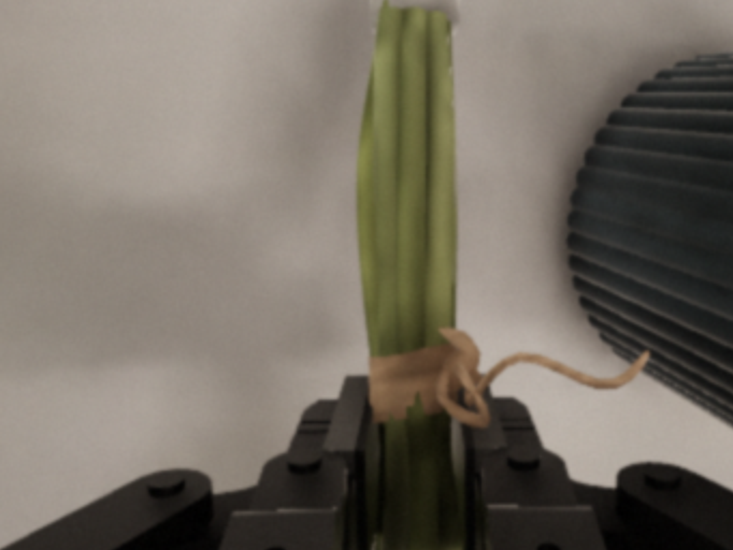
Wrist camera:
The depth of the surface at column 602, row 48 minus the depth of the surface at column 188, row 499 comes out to 10 cm.
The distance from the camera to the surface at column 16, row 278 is 19 cm.
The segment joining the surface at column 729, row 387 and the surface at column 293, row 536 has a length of 10 cm.
